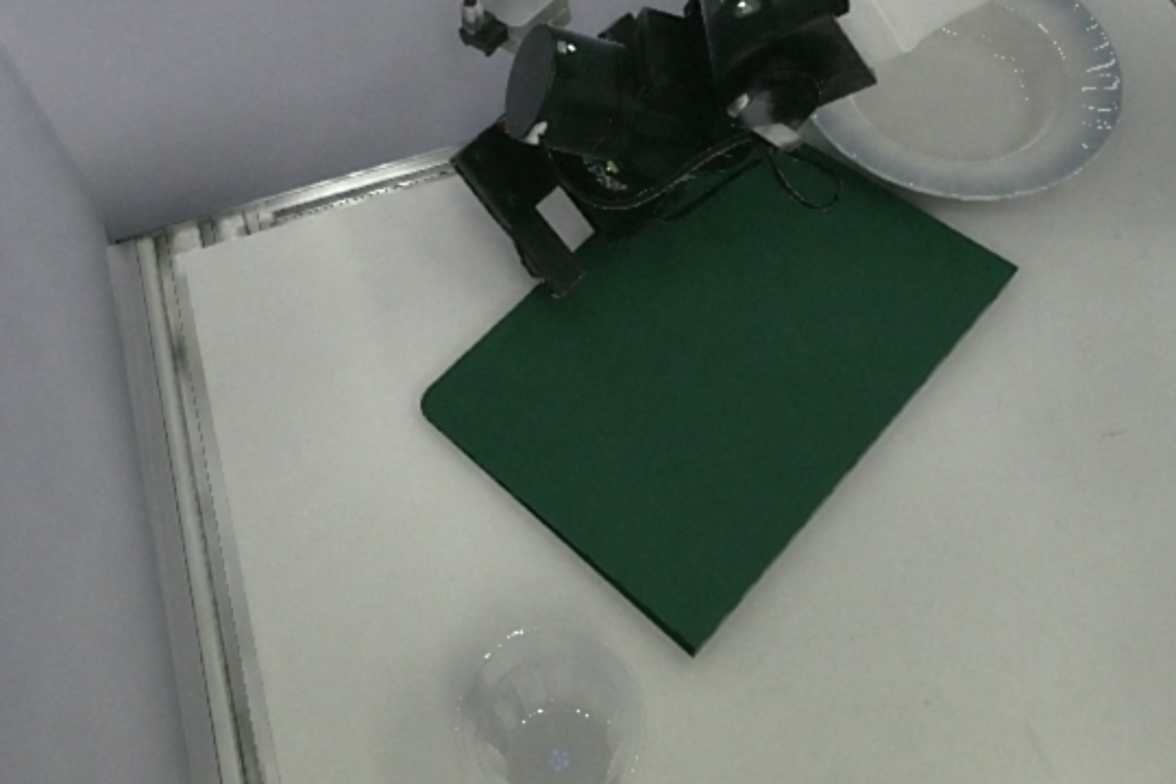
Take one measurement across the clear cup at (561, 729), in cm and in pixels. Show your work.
True span ≈ 8.3 cm
Opposite edges: (465, 681), (635, 767)
Span in the image = √((635 − 465)² + (767 − 681)²) = 191 px
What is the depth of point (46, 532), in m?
0.546
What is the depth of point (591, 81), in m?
0.585
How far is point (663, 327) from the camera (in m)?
0.756
